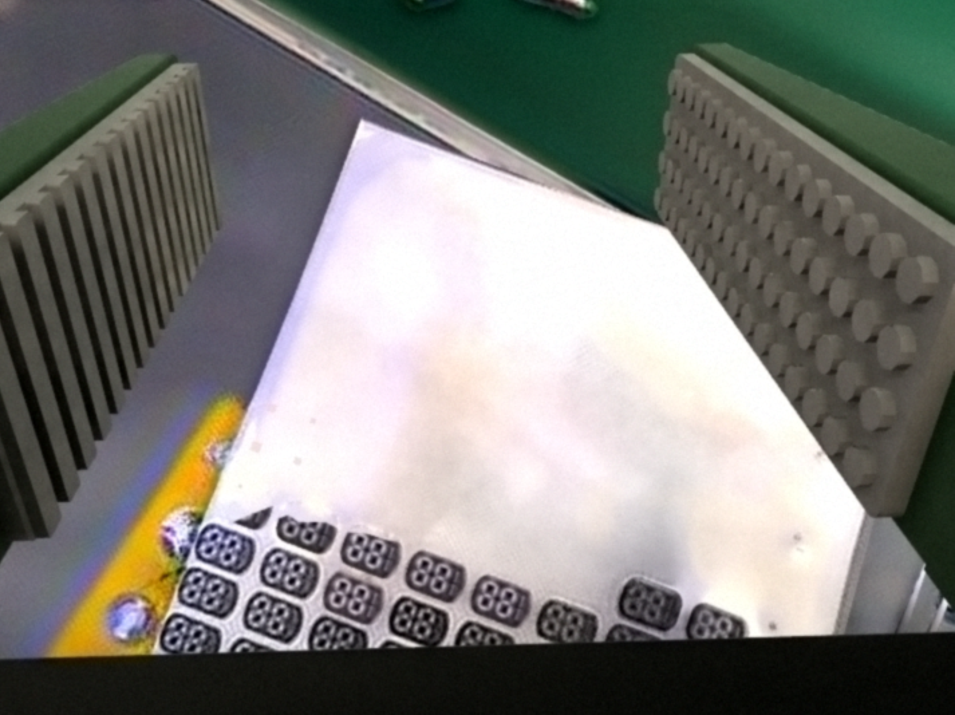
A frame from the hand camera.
Measured only along the gripper's pointing direction, how far away from the fingertips is the spot at pixel x=781, y=62? Round it.
21 cm.

Tell me whether the spot at pixel x=769, y=459 is above or below the gripper axis in the wrist view, and how far. Round it.
14 cm down.

how far ahead of the gripper tips is the spot at pixel x=769, y=459 along its axis
Round it.
11 cm.

left or right to line up w/ the spot at pixel x=769, y=459?
Right.

By how much, and which way, is the spot at pixel x=781, y=62 off to the side of the gripper? Round it.
13 cm to the right.

How far is the spot at pixel x=445, y=2 from the end effector fingertips? Round it.
23 cm.

